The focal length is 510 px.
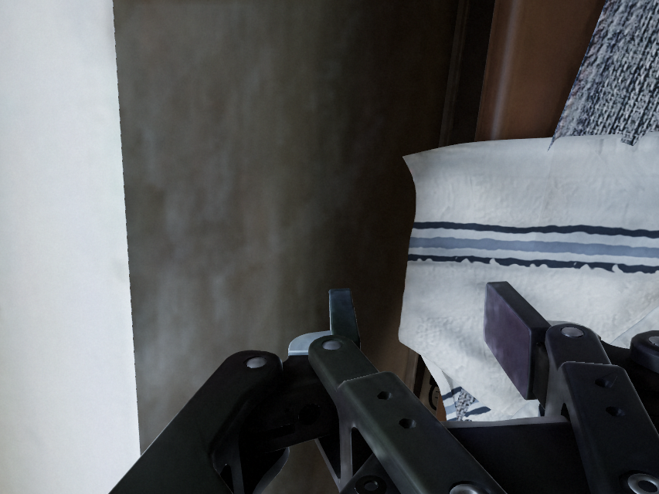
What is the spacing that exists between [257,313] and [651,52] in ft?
0.571

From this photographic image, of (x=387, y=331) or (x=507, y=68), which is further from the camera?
(x=387, y=331)

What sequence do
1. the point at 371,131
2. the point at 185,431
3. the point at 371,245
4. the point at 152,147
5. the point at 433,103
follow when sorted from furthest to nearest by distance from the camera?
1. the point at 433,103
2. the point at 371,245
3. the point at 371,131
4. the point at 152,147
5. the point at 185,431

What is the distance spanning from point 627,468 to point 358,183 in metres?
0.278

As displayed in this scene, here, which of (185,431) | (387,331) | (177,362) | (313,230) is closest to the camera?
(185,431)

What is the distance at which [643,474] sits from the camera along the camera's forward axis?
73 millimetres

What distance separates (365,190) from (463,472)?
0.297 metres

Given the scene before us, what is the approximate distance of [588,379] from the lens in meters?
0.097

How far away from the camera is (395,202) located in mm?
491

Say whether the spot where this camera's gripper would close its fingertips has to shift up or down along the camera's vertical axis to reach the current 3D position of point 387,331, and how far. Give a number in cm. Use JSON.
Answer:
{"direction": "down", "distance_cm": 7.7}

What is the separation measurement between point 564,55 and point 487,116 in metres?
0.033

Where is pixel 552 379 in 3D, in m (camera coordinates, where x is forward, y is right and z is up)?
(0.114, 0.051, -0.030)

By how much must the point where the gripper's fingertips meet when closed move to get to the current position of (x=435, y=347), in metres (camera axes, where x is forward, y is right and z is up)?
(0.054, 0.018, -0.024)

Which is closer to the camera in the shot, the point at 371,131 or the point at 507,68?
the point at 507,68

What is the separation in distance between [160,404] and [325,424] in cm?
6.1

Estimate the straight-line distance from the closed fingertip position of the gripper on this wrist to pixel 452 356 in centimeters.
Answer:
6.4

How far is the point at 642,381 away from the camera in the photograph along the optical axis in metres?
0.117

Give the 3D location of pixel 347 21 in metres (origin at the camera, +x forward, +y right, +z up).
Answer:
(0.262, 0.009, 0.116)

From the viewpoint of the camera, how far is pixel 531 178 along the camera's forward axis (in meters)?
0.193

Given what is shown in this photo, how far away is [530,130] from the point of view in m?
0.193

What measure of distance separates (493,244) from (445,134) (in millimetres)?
575

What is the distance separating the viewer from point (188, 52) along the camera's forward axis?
0.453ft

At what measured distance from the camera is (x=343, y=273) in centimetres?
34.3

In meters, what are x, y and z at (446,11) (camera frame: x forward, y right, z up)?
(0.607, 0.140, 0.284)

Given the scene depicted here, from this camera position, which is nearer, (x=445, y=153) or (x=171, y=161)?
(x=171, y=161)

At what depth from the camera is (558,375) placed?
107mm

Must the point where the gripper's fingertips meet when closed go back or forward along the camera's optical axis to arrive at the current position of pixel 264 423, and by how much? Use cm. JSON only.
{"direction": "back", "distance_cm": 5.6}
